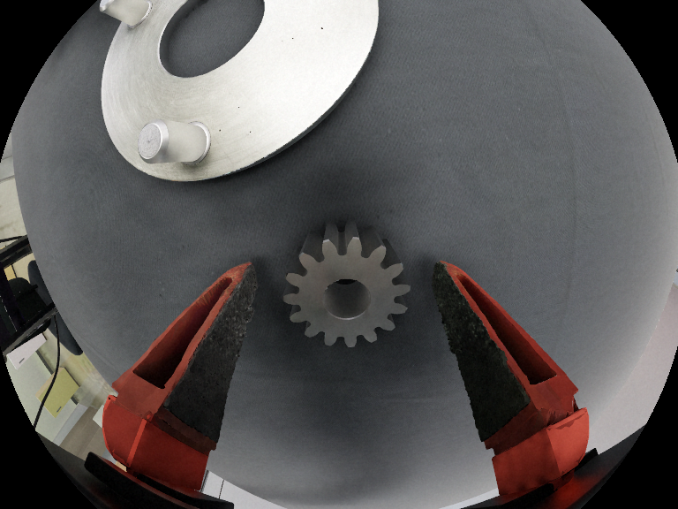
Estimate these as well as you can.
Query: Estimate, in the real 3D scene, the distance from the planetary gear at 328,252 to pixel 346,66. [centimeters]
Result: 6.4
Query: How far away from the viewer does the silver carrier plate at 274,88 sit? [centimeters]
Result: 6.9
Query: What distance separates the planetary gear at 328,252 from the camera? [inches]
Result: 2.8
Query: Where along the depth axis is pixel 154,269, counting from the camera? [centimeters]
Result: 10.2
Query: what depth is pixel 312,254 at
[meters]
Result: 0.074
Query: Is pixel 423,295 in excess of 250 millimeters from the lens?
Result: No.
